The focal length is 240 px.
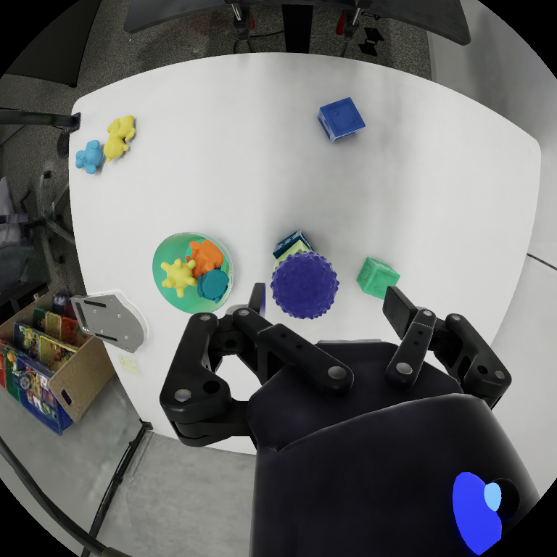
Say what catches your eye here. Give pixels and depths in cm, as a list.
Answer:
- yellow knobbed ball [183, 271]: 38.2 cm
- purple ball [311, 285]: 25.4 cm
- green cube [379, 273]: 38.4 cm
- silver metal plate [110, 310]: 50.0 cm
- chair [11, 273]: 68.9 cm
- blue cube [348, 120]: 29.1 cm

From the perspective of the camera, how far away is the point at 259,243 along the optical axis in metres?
0.431

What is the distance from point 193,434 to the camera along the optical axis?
2.54 inches

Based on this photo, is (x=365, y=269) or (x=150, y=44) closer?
(x=365, y=269)

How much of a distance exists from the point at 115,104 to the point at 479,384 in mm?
652

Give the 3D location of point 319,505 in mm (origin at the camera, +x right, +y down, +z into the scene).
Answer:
(7, 38, 26)

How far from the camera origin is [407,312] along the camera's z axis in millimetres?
122

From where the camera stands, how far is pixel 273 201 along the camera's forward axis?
0.399 metres

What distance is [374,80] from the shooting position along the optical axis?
0.293 m

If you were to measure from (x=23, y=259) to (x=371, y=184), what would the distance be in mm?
1603

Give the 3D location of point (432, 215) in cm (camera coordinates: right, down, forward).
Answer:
(30.2, -12.3, 38.3)

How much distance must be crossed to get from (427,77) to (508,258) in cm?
97.8

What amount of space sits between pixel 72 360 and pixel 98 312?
1.704 feet

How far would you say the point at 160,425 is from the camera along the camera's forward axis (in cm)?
74.2

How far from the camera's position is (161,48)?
0.685m

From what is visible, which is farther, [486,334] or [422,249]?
[486,334]

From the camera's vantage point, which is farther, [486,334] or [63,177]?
[63,177]

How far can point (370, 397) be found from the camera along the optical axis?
0.220ft
